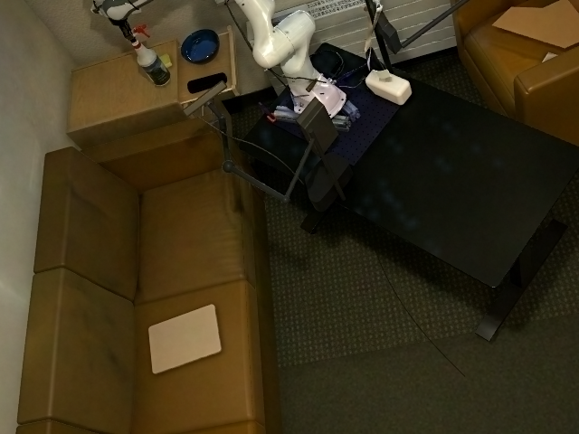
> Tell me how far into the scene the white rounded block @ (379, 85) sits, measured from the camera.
around 279 cm
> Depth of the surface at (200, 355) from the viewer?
around 286 cm
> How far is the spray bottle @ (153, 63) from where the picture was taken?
around 308 cm
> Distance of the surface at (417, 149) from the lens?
around 270 cm
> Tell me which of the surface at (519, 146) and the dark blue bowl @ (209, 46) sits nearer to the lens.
the surface at (519, 146)
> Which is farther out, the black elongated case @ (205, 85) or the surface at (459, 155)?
the black elongated case @ (205, 85)
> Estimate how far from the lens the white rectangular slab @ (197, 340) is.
around 290 cm
